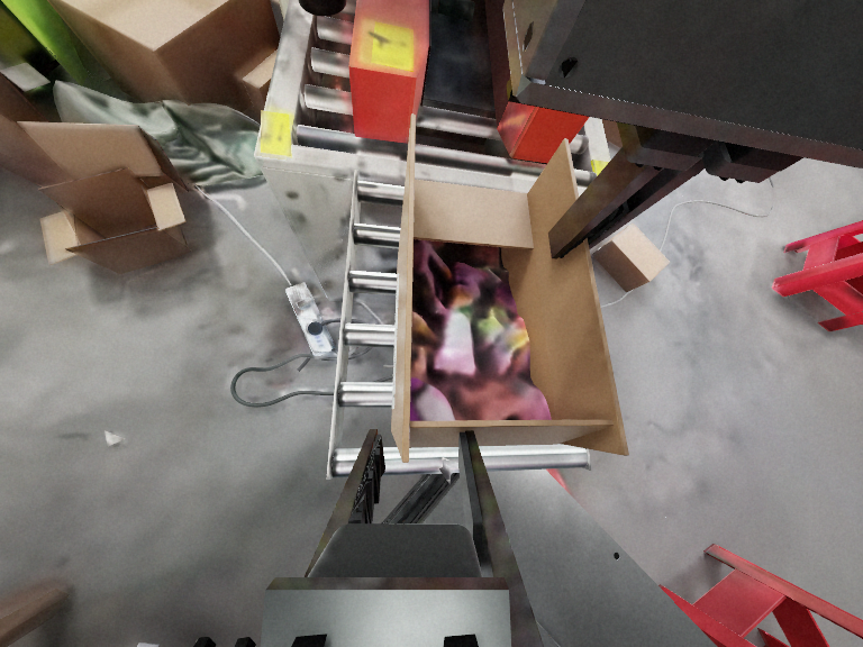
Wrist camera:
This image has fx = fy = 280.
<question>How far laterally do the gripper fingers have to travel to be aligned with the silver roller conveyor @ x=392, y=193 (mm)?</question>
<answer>left 47 mm</answer>
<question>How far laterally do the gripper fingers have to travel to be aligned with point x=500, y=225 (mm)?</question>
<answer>right 60 mm</answer>
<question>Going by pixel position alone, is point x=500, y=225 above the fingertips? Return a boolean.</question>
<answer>true</answer>
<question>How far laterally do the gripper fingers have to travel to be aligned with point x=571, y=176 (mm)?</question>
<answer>right 95 mm</answer>
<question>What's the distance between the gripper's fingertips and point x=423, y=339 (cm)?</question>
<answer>9.5 cm</answer>
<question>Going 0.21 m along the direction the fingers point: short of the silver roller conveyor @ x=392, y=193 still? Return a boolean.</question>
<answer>true</answer>
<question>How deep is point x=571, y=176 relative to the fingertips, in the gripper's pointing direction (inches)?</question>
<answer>3.1 in</answer>
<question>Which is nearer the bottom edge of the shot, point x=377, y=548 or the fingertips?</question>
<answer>point x=377, y=548</answer>
